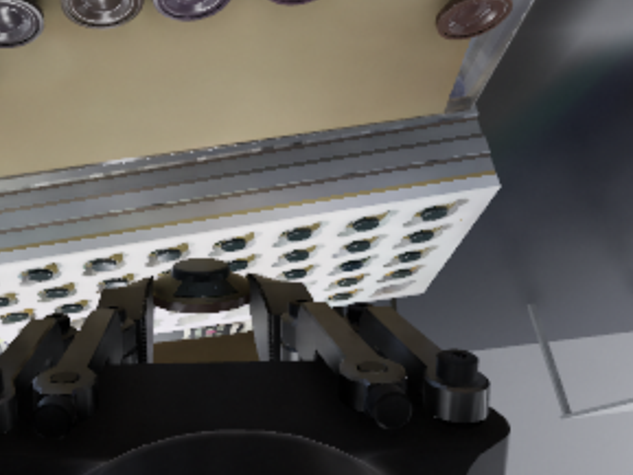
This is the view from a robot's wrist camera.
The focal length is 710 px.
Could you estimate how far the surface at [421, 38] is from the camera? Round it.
36 cm
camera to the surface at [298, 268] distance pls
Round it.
58 cm
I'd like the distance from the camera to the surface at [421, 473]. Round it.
11 cm
